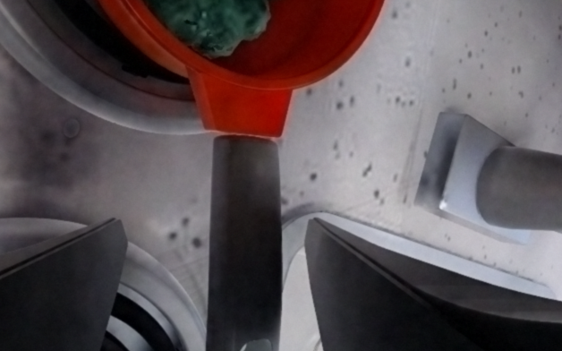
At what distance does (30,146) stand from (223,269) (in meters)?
0.07

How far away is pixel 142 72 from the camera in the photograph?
119 mm

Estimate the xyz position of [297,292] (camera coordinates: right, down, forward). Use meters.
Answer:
(0.010, 0.075, 0.270)

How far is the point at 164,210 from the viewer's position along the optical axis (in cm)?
14.4

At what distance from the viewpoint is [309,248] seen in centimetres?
11.5

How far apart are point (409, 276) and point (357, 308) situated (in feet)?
0.06

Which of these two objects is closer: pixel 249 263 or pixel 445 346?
pixel 445 346

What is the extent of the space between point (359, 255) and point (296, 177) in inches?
4.06

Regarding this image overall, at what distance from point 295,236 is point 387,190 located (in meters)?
0.06

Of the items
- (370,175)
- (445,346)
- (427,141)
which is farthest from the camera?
(427,141)

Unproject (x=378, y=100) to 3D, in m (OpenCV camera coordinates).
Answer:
(0.045, -0.034, 0.200)

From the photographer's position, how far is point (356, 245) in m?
0.08

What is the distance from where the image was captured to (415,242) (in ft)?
0.72

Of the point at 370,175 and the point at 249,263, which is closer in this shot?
the point at 249,263

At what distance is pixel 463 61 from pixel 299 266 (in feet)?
0.49

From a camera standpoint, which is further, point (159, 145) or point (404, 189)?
point (404, 189)

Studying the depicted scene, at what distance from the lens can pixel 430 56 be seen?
21.8cm

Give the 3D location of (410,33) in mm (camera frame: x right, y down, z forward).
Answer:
(61, -67, 208)

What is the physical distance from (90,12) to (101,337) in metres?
0.08

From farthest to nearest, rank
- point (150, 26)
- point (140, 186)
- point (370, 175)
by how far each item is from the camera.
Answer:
point (370, 175), point (140, 186), point (150, 26)

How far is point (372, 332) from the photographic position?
6.8cm

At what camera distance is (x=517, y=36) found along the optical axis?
0.856 ft

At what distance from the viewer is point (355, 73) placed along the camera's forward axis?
0.623ft
